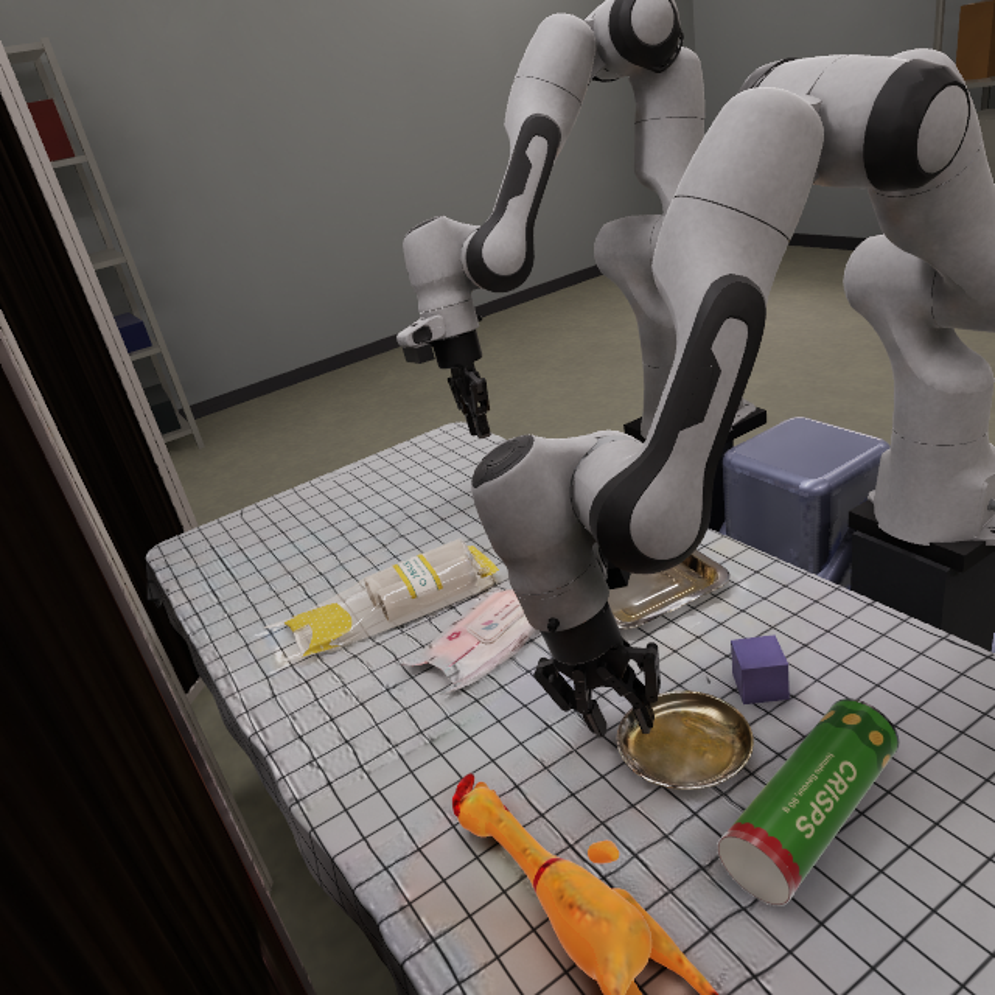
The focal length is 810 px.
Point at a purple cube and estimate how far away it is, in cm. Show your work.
Pixel: (754, 686)
Endpoints: (756, 637), (763, 702)
Size in the image = sqrt((763 - 756)^2 + (702 - 637)^2) = 65 px
True size: about 7.1 cm
Depth = focal length * true size / size in the image = 810 * 7.1 / 65 = 88.5 cm
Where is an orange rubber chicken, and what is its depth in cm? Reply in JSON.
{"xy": [602, 924], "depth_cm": 63.8}
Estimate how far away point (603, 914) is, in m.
0.644
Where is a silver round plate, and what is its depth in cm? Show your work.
Pixel: (681, 745)
Endpoints: (617, 740), (754, 740)
Size in the image = 754 - 617 = 137 px
True size: about 14.1 cm
Depth = focal length * true size / size in the image = 810 * 14.1 / 137 = 83.4 cm
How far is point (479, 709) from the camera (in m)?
0.969
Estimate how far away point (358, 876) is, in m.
0.794
